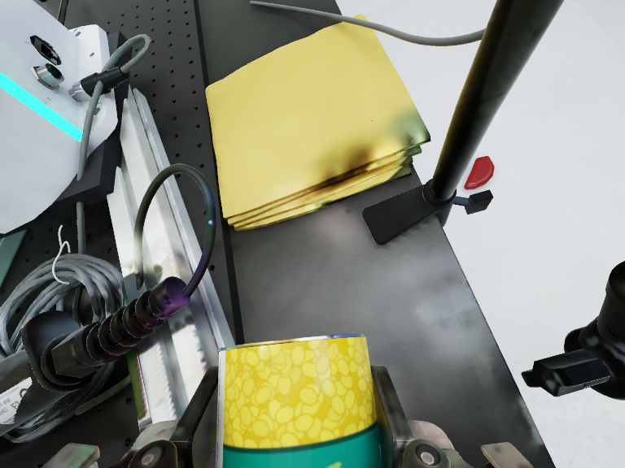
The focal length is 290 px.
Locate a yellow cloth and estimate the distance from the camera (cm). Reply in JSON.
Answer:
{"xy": [273, 136], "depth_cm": 24.8}

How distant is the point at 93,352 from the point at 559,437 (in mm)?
958

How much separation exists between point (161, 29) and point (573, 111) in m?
1.171

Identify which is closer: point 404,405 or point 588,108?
point 404,405

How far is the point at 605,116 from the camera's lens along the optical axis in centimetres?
89.1

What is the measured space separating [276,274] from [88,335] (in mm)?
117

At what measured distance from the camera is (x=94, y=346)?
0.515ft

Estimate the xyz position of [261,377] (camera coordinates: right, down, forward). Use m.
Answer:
(-0.017, 0.048, 0.097)

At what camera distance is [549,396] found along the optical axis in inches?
27.74

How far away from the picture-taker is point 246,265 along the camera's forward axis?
0.232m

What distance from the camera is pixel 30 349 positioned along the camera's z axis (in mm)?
160

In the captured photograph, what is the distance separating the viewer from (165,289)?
0.474 ft

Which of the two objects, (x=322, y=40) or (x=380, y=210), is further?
(x=322, y=40)

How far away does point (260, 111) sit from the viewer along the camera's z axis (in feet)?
0.863

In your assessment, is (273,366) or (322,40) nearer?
(273,366)

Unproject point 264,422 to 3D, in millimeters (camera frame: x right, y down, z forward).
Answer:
(-15, 60, 92)

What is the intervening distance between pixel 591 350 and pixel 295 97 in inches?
9.98

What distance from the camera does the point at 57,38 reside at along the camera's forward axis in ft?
0.835
